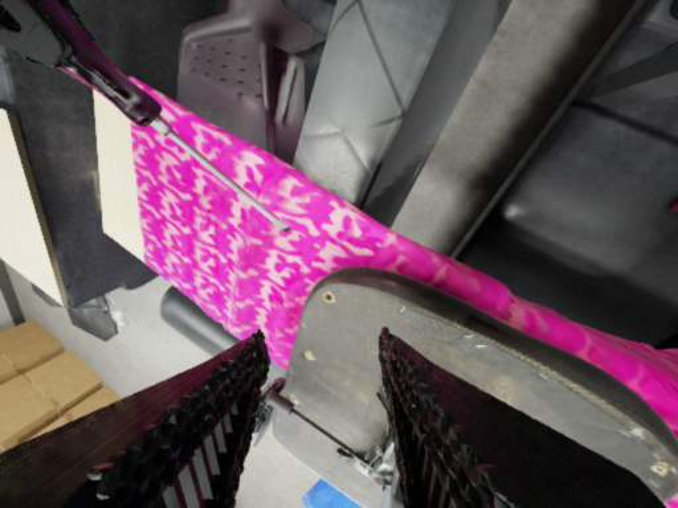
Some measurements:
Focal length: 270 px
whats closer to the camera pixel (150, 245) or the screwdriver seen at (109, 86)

Looks like the screwdriver seen at (109, 86).

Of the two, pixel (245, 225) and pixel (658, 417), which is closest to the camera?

Pretty sure it's pixel (658, 417).

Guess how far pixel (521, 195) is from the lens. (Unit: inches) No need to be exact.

The camera is 24 in from pixel (521, 195).

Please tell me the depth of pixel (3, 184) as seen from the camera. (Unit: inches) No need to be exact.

29 in, roughly.

